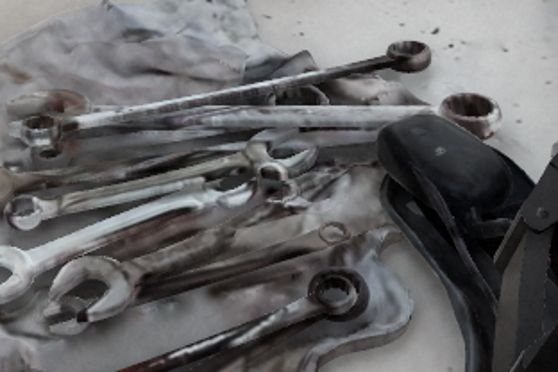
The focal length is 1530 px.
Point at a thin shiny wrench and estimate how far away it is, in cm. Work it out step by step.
Pixel: (49, 135)
Opposite edges: (20, 134), (432, 52)
Size in the image = √((432 - 20)² + (134 - 52)²) = 420 px
Physical size ≈ 21.1 cm
Distance from the camera = focal length × physical size / size in the image = 1530 × 21.1 / 420 = 76.9 cm
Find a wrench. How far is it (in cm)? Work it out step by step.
Pixel: (245, 163)
Opposite edges: (5, 207), (319, 146)
Size in the image = √((319 - 5)² + (207 - 146)²) = 320 px
Physical size ≈ 14.8 cm
Distance from the camera = focal length × physical size / size in the image = 1530 × 14.8 / 320 = 70.8 cm
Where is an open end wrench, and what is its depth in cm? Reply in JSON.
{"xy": [222, 233], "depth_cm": 68.4}
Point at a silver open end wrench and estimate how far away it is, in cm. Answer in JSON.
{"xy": [65, 249], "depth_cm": 68.0}
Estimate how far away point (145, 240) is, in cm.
68.8
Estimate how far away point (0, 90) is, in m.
0.76
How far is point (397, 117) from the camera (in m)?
0.71
